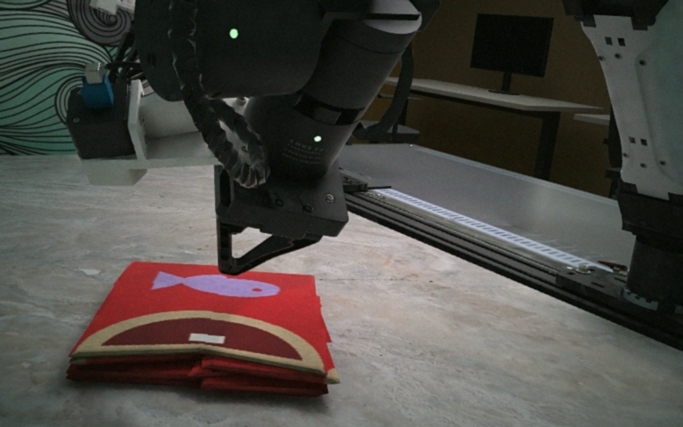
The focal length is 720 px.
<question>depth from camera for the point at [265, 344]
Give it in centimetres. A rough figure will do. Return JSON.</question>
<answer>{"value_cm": 50}</answer>
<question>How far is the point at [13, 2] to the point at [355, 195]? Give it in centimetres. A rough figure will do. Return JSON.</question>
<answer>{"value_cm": 62}</answer>
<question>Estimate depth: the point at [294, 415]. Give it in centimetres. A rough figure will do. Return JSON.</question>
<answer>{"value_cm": 45}</answer>
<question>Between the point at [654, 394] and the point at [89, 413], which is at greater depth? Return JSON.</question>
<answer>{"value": "point at [654, 394]"}</answer>
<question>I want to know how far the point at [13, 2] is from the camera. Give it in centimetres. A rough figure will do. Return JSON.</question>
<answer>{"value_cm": 114}</answer>
